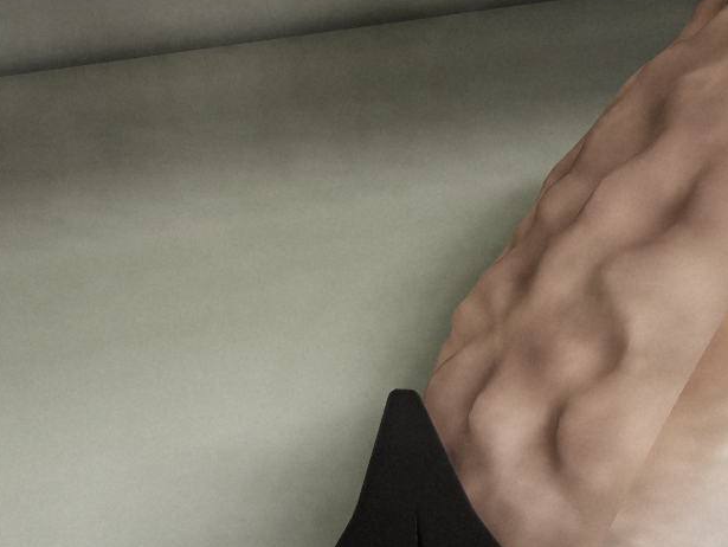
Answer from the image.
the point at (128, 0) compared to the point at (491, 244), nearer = point at (491, 244)
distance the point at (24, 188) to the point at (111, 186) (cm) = 3.3
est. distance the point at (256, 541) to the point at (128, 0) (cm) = 21.6
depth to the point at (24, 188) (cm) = 26.6
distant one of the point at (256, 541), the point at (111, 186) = point at (111, 186)
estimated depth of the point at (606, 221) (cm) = 9.1
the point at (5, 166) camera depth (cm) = 27.2
